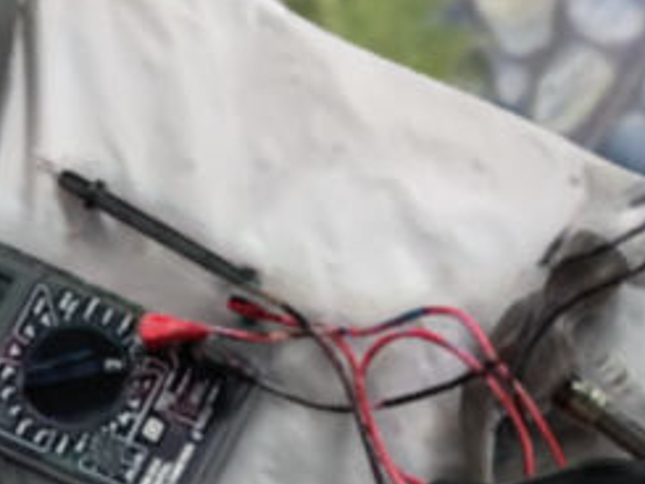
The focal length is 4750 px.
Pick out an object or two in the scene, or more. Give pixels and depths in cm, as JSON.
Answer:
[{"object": "black multimeter", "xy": [38, 335], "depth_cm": 178.1}]

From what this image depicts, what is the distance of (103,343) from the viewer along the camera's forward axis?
177.7 cm

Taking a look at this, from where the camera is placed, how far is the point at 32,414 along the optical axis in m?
1.773

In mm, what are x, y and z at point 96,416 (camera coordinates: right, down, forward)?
(-84, 65, 1769)

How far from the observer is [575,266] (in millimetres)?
1756

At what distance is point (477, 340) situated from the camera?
1.749 m

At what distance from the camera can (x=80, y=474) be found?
5.784 ft

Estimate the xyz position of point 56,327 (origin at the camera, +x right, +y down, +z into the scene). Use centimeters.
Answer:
(-10.0, 3.2, 178.1)

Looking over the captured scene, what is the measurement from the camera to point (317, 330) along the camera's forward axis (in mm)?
1770

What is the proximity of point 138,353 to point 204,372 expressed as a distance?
26 millimetres

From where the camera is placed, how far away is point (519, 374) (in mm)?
1738

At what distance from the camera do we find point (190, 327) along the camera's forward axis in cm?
176.5
